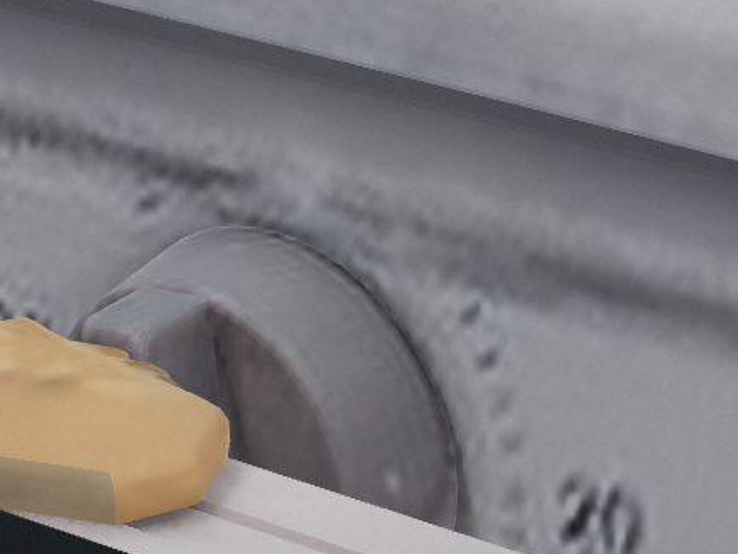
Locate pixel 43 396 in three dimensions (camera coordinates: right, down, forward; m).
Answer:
(-0.023, 0.008, 0.457)

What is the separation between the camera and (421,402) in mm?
605

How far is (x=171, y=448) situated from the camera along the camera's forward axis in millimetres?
450

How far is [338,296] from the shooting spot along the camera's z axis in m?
0.606

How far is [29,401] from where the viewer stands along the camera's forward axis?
1.498ft

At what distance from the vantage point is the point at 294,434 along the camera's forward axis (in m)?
0.601

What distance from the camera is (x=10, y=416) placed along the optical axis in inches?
17.90

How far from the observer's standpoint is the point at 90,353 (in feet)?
1.523

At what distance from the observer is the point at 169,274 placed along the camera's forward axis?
60.9cm

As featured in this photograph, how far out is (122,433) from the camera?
0.451m

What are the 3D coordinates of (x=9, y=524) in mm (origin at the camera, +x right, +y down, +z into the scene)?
(-23, 16, 410)

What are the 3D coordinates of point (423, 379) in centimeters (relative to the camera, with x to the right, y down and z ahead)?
(0.5, 1.0, 60.5)
